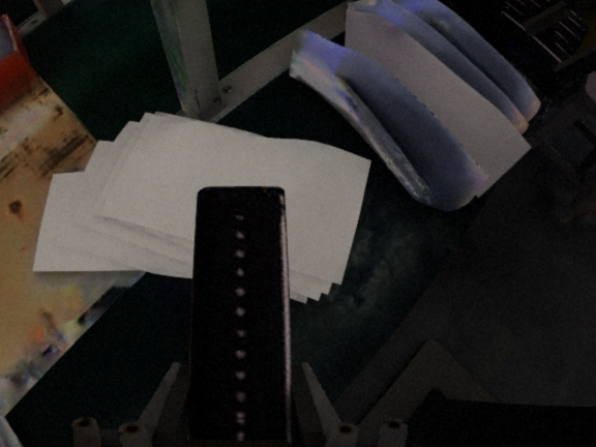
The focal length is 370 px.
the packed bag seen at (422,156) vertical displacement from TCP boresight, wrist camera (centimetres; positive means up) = 13.9
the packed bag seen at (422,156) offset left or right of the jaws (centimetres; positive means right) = 16.5
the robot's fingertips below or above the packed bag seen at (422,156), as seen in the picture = below
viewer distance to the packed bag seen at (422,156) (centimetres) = 30.2
